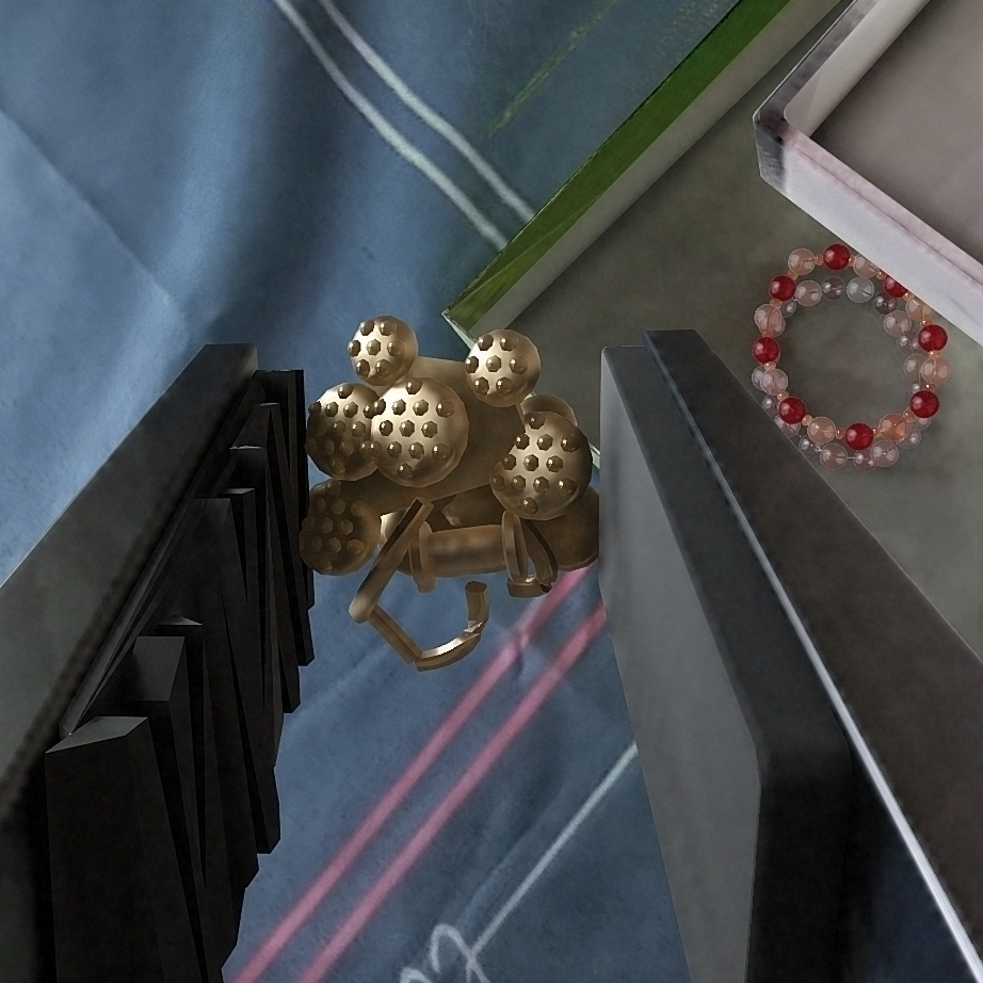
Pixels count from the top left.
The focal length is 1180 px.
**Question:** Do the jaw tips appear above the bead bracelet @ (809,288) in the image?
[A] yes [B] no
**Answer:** B

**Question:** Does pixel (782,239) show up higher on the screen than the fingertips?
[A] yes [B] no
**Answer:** A

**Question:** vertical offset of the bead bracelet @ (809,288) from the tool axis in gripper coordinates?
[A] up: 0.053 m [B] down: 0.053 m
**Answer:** B

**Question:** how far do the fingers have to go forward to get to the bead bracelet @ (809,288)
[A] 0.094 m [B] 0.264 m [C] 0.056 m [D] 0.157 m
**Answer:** B

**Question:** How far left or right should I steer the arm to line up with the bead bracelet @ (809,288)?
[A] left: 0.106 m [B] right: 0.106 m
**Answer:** B

